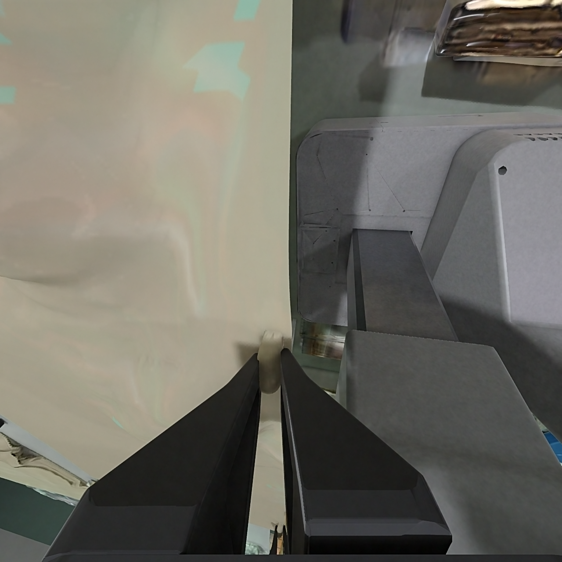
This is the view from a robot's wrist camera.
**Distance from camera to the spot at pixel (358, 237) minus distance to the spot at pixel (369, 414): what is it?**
around 29.6 cm

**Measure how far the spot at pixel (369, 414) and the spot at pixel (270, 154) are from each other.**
around 22.6 cm

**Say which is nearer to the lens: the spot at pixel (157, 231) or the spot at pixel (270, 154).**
the spot at pixel (270, 154)

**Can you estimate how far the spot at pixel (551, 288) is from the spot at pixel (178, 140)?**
around 46.2 cm

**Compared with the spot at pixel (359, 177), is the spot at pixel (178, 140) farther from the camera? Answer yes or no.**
no

